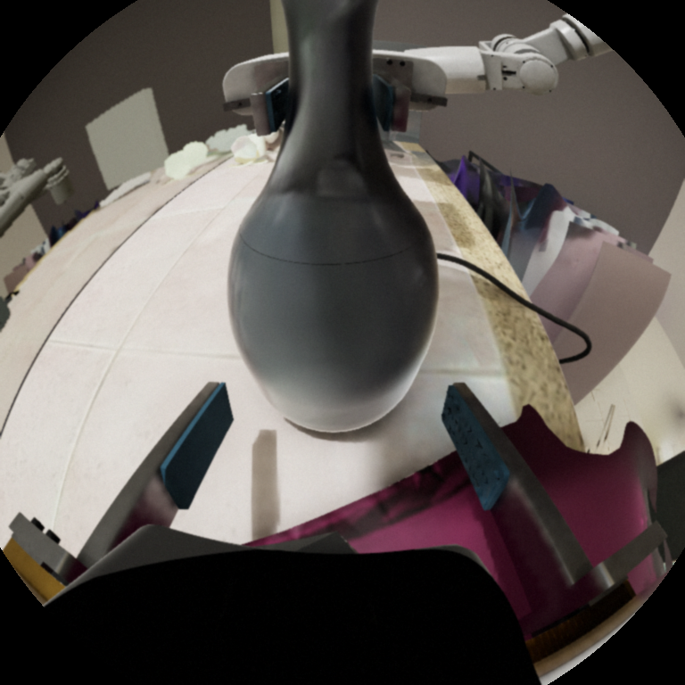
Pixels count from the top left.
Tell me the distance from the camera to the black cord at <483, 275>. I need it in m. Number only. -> 0.225
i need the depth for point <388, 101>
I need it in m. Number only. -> 0.073
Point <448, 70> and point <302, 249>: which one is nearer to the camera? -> point <302, 249>
